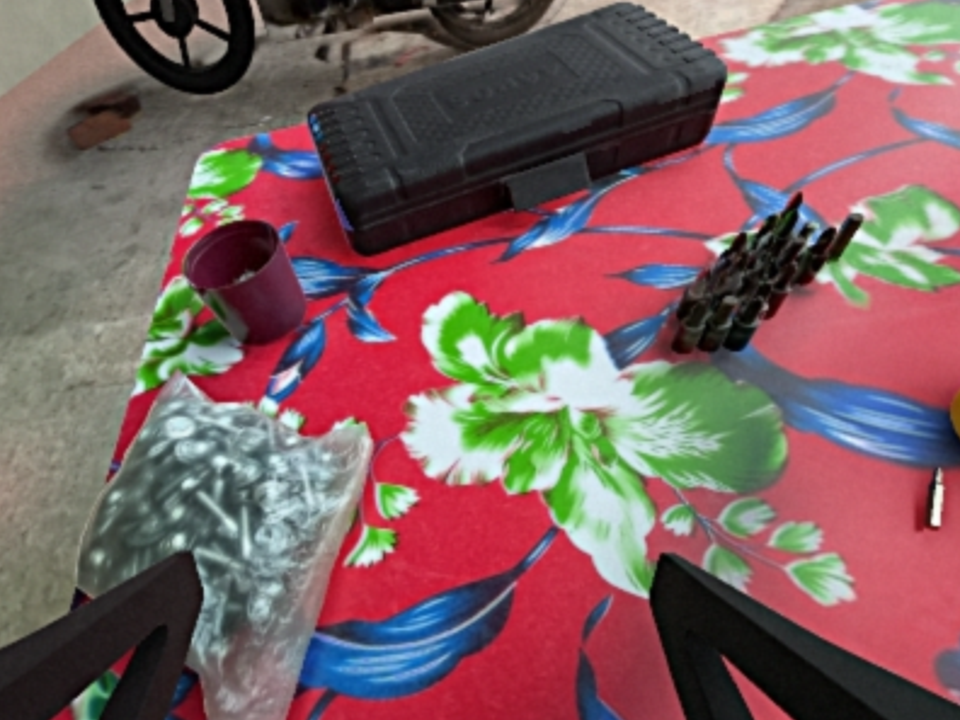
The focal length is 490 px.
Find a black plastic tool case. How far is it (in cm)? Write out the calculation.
Location: (587, 98)
Opposite edges: (327, 188), (717, 57)
Apparent span = √((717 − 327)² + (188 − 57)²) = 411 px
True span ≈ 24.3 cm
Depth = focal length × true span ÷ apparent span = 490 × 24.3 ÷ 411 = 29.0 cm
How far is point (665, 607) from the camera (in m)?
0.100
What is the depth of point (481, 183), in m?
0.294
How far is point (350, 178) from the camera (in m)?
0.289
